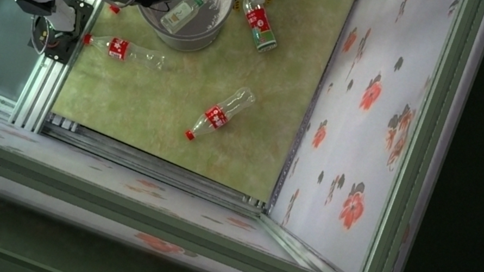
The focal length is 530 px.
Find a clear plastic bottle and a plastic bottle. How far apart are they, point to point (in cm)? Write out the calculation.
Clear plastic bottle: at (220, 114), depth: about 160.1 cm
Plastic bottle: at (263, 32), depth: about 164.5 cm
Gap in the image plane: about 28.4 cm
Depth gap = 164.5 - 160.1 = 4.4 cm
Total distance = sqrt(gap in the image plane^2 + depth gap^2) = sqrt(28.4^2 + 4.4^2) = 28.7 cm
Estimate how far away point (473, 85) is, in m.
2.64
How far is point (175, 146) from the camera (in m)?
1.63
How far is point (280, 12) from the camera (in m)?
1.72
